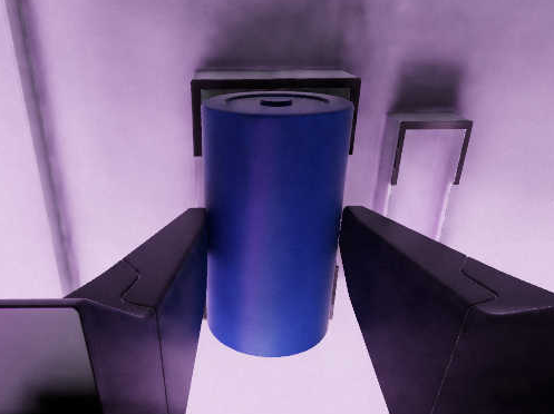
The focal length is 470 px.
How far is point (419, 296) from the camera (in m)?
0.074
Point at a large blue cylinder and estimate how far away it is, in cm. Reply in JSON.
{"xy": [268, 284], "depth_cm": 10.5}
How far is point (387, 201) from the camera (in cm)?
13.1
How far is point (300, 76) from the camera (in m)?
0.111
